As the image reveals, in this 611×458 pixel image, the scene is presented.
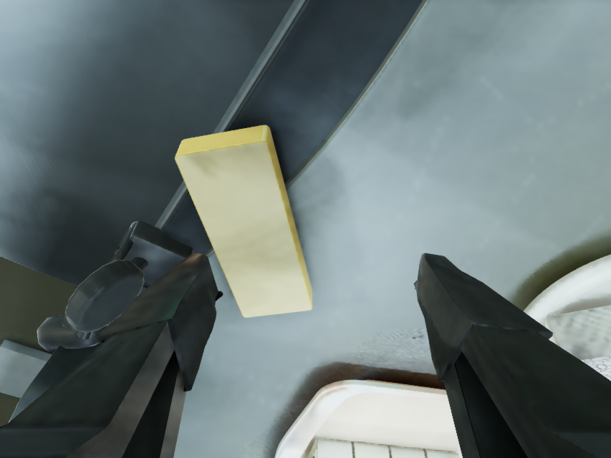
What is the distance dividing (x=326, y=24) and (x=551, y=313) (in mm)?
146

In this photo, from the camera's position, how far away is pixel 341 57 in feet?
0.41

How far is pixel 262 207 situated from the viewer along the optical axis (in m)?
0.14

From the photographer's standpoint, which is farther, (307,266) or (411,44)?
(307,266)

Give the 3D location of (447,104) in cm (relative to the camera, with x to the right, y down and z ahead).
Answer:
(4.2, -3.7, 13.4)

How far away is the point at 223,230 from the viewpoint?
0.15 metres

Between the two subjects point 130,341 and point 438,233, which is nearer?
point 130,341

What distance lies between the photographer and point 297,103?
135 millimetres

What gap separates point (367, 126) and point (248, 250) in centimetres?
5.8

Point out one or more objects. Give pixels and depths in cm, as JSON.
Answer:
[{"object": "yellow block", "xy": [276, 284], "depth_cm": 16.8}]

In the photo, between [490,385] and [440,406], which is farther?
[440,406]

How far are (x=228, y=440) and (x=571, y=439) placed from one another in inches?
9.77

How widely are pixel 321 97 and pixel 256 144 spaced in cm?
2.4

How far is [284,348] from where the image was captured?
21.4cm

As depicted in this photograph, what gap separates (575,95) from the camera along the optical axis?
133mm

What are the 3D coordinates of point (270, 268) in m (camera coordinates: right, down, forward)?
(-0.013, 0.014, 0.163)

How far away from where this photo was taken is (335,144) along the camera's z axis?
0.463 ft

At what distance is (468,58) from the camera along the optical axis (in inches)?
4.92
